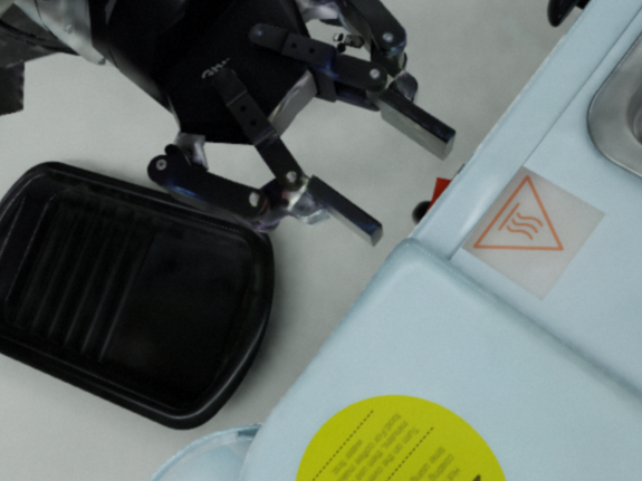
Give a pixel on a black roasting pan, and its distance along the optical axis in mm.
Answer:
[121, 326], 433 mm

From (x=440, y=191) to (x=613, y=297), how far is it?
6.9 centimetres

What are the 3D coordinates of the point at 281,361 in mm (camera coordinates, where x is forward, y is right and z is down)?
(398, -28, 86)

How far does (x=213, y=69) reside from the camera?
0.26 metres

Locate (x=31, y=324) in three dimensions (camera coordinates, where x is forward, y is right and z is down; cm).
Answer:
(45.0, -23.4, 6.8)

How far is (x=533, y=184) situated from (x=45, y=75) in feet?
1.58

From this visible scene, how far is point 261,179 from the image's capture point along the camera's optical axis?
1.432 feet

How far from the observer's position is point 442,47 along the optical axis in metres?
0.43

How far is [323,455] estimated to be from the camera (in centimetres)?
17.6

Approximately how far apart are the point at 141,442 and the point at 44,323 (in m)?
0.13

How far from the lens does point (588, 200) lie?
7.09 inches

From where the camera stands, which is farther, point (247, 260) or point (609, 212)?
point (247, 260)

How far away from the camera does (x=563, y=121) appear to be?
0.618 feet

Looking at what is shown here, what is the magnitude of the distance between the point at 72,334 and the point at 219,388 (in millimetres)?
149

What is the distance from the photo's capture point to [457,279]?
0.589 ft

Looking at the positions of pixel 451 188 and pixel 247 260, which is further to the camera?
pixel 247 260

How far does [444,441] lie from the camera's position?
169mm

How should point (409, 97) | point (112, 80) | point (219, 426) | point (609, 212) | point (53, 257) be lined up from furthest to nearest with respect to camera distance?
point (112, 80), point (53, 257), point (219, 426), point (409, 97), point (609, 212)
